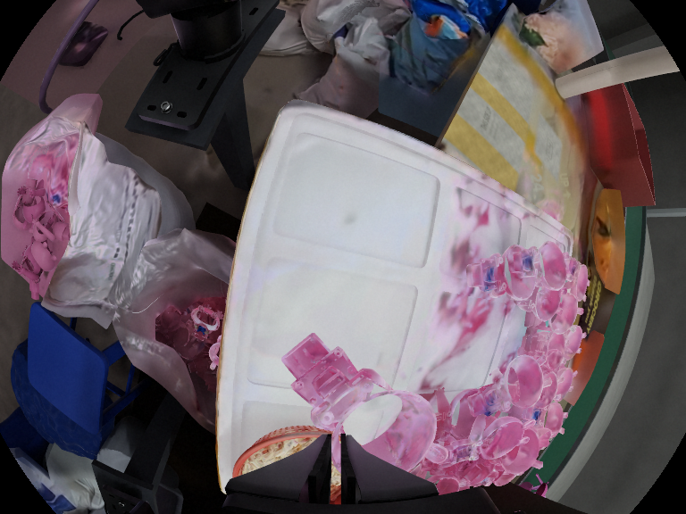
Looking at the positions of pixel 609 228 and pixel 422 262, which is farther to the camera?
pixel 609 228

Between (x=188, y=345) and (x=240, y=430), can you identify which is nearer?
(x=240, y=430)

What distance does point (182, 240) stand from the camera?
0.329 metres

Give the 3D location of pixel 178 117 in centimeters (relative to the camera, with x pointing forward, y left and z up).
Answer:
(17.7, 14.3, 12.1)

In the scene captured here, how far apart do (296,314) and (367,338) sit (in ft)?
0.238

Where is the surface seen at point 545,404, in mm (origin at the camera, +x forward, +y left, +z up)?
(272, -303, -221)

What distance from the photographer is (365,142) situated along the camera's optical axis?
231 mm

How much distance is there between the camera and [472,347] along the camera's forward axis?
28.4 centimetres

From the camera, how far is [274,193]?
0.212 metres

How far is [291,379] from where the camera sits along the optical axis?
22.5 cm

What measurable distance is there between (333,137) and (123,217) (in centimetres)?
35.6

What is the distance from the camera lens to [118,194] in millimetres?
293

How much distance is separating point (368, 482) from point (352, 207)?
208mm

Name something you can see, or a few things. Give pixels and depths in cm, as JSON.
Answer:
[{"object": "blue stool", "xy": [69, 376], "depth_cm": 33.8}, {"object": "white sack", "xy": [100, 221], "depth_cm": 27.0}]

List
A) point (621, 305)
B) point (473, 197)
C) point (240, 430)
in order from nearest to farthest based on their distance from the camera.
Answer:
1. point (240, 430)
2. point (473, 197)
3. point (621, 305)

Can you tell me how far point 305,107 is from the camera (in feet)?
0.686

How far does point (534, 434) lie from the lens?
0.206 meters

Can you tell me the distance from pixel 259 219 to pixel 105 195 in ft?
0.936
